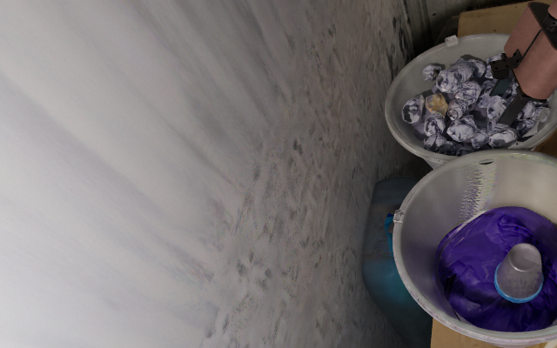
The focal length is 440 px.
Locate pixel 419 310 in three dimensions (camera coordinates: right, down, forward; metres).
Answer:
(0.337, 0.325, 1.057)

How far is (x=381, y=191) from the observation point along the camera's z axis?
3.618 feet

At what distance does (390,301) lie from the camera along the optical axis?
1035 mm

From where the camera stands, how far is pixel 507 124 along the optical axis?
780mm

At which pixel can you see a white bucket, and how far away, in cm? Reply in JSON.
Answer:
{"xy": [418, 249], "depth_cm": 77.0}

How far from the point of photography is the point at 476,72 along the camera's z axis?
34.75 inches

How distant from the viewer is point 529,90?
68.4 centimetres

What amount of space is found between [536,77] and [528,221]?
248mm

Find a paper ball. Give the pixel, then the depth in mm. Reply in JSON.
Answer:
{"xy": [456, 111], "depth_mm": 824}

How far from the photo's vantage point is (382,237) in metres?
1.025

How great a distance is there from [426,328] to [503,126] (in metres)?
0.629

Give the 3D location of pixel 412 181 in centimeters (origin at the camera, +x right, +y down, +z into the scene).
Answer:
(32.9, 1.8, 109.1)

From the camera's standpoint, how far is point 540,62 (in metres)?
0.658

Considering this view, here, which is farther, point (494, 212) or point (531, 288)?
point (494, 212)

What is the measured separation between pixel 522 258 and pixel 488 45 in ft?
1.503

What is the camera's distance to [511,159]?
0.721 metres

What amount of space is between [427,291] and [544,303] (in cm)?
18.0

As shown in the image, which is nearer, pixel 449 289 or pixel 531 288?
pixel 531 288
